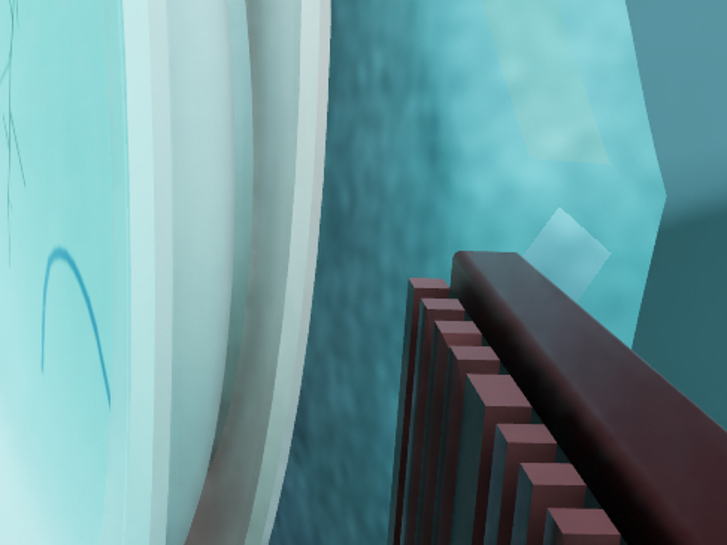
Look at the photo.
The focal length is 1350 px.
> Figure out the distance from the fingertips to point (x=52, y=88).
Distance is 11.7 centimeters.
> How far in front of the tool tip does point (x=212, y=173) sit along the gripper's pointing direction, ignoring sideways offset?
3.7 centimeters in the pointing direction.
